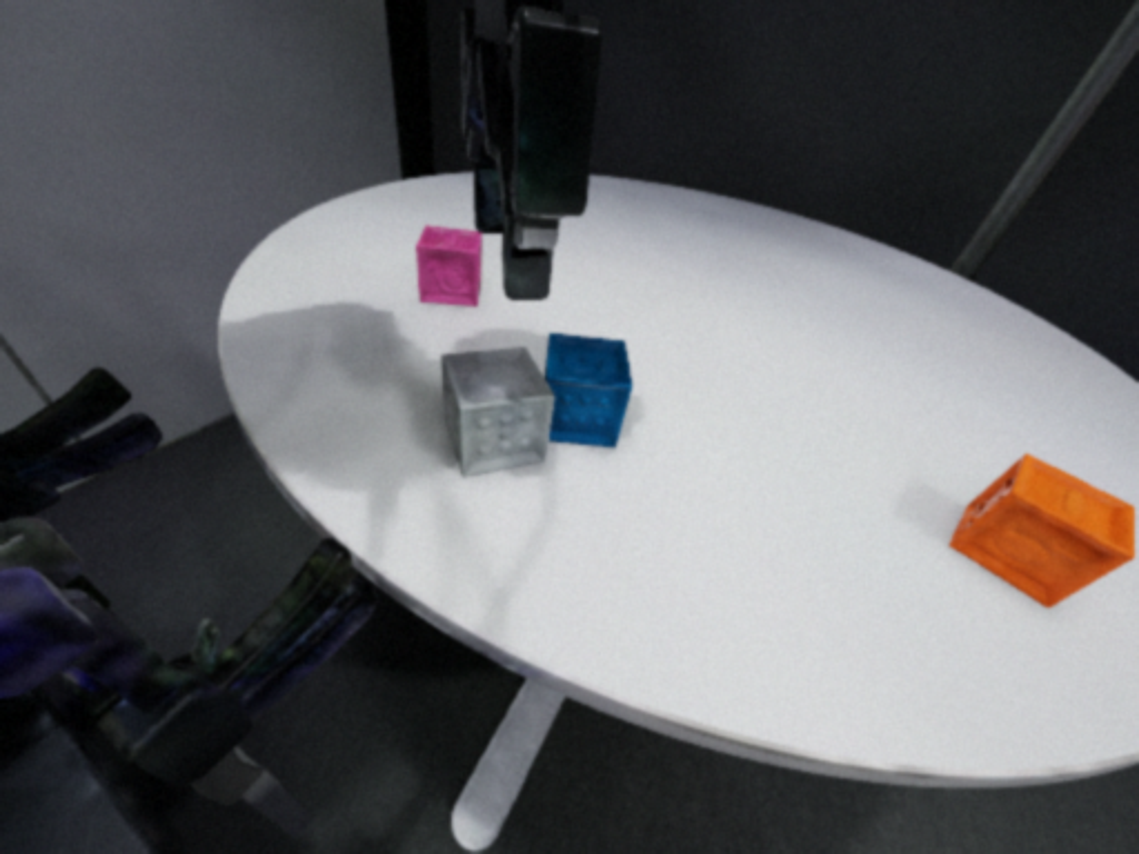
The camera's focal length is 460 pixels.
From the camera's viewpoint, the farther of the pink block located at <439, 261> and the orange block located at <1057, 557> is the pink block.
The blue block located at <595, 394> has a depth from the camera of 0.29 m.
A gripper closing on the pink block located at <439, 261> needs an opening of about 0.06 m.
